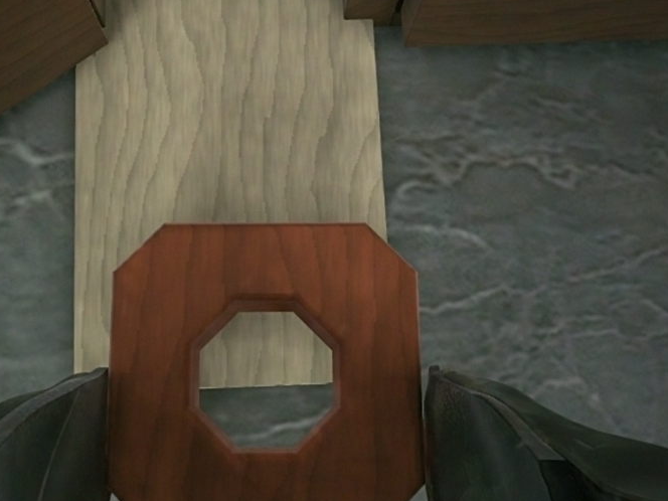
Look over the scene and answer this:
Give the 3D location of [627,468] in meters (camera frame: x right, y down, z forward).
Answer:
(0.023, 0.017, 0.067)

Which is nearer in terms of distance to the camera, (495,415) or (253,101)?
(495,415)

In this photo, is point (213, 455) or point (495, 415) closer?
point (495, 415)

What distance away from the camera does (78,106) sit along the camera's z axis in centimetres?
16.2

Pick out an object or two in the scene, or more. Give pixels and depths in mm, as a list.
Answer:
- reddish-brown block (352, 290): 115 mm

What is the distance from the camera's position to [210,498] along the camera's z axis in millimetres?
109

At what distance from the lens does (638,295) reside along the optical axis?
0.169 meters

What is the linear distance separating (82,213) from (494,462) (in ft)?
0.323

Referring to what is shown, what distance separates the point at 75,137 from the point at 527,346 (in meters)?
0.097

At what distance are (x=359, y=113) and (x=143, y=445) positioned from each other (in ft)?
0.273

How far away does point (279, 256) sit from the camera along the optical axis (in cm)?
11.5

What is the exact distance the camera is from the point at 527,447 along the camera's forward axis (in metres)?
0.075

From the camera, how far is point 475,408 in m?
0.093

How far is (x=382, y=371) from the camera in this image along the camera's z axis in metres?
0.113

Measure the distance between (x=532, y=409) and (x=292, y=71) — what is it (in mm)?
100

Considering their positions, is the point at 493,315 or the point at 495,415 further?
the point at 493,315

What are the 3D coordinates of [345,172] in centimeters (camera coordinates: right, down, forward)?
(0.2, -1.5, 16.4)

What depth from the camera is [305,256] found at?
0.115 m
